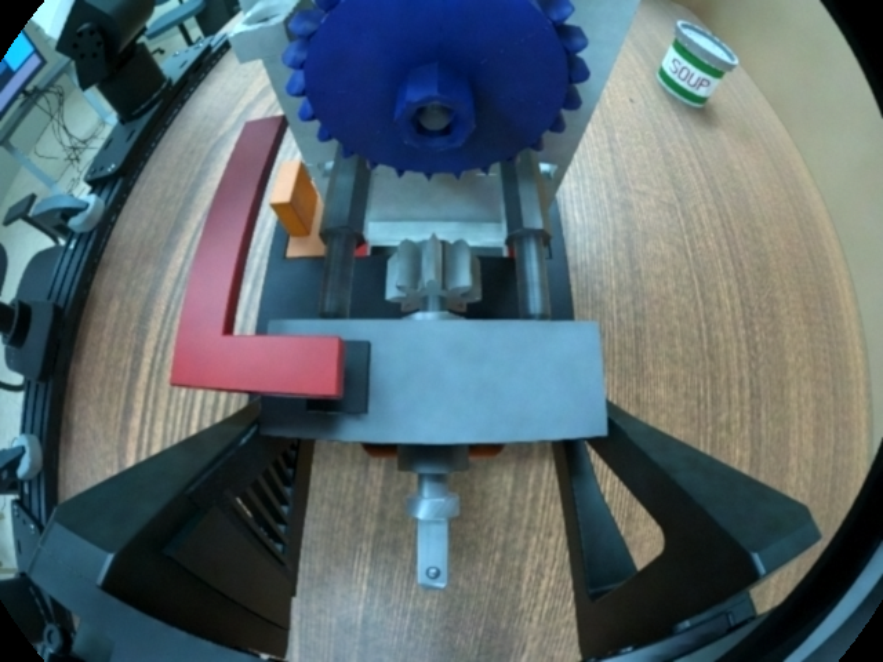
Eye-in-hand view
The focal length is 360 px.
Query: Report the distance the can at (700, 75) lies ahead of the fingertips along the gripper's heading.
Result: Around 24.2 centimeters to go.
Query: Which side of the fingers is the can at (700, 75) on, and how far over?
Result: Should be 26.0 centimeters right.
